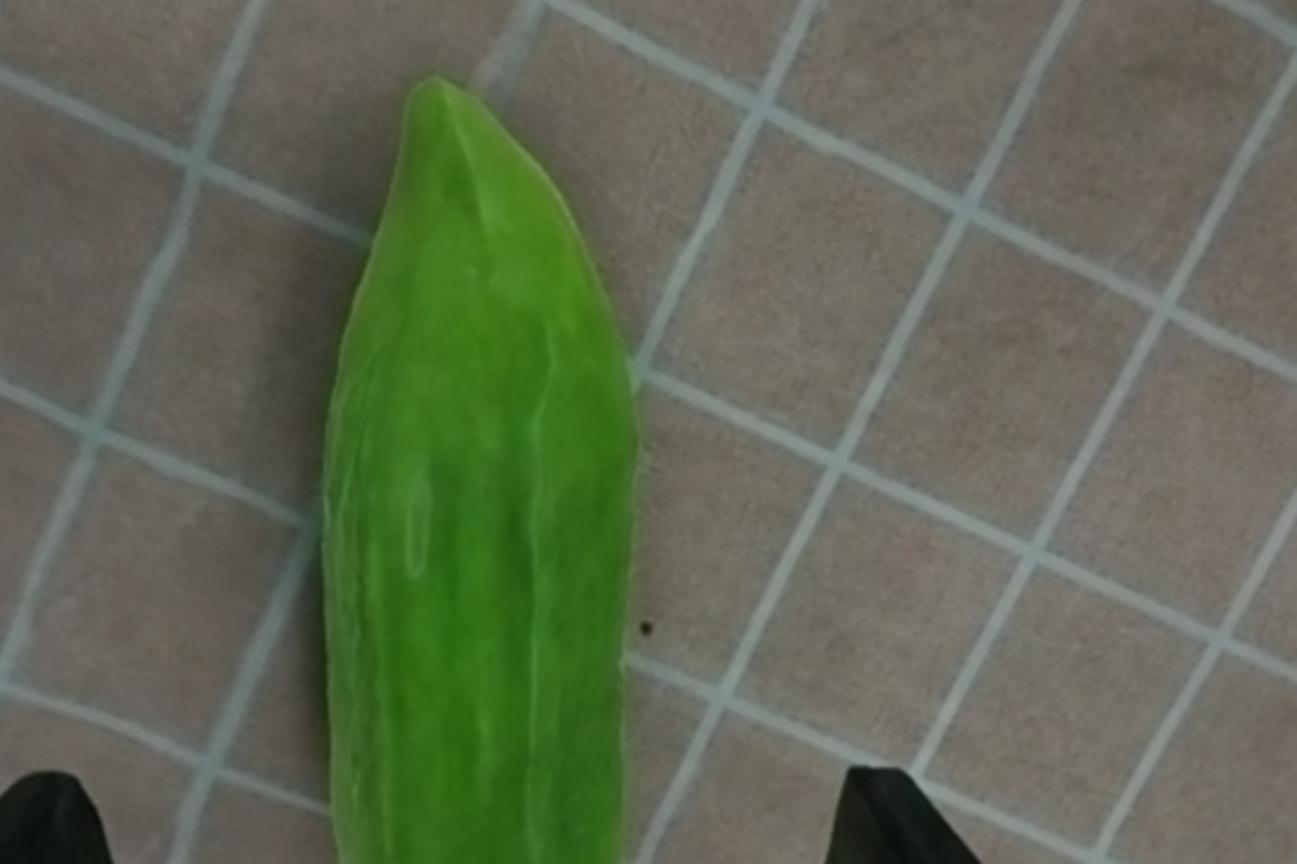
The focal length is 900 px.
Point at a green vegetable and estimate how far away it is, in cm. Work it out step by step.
Pixel: (507, 737)
Edges: (326, 521), (633, 534)
Span in pixels = √((633 − 326)² + (534 − 521)²) = 307 px
Physical span ≈ 4.3 cm
Depth = focal length × physical span / span in pixels = 900 × 4.3 / 307 = 12.6 cm
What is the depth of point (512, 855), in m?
0.120
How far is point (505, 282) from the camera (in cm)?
11.4
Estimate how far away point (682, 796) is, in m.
0.166
